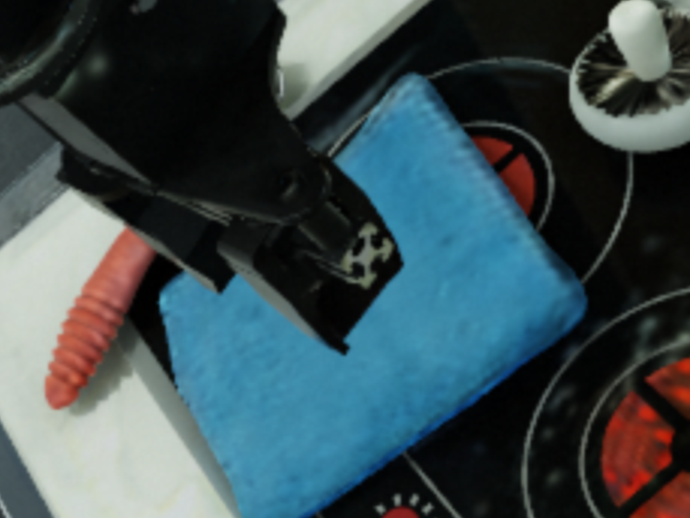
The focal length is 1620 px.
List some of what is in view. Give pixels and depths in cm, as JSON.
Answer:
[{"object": "red handled utensil", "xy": [91, 323], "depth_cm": 49.9}]

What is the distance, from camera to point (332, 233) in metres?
0.31

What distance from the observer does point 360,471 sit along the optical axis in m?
0.43

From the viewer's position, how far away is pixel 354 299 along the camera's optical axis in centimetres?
35.9

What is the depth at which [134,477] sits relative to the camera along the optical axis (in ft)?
1.57

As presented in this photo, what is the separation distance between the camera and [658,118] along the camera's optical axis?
43.0 centimetres

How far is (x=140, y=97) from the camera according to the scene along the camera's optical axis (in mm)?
311

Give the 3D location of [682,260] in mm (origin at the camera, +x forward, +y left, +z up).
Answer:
(427, -87, -1)

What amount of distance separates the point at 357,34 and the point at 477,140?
7.9 cm

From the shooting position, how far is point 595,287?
1.426 ft

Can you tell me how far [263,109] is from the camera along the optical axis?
31.7cm

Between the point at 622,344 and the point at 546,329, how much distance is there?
0.77 inches

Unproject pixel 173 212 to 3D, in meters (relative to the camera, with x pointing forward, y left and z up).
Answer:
(0.367, 0.039, 0.011)

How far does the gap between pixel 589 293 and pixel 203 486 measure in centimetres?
12.3

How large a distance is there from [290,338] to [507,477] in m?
0.08
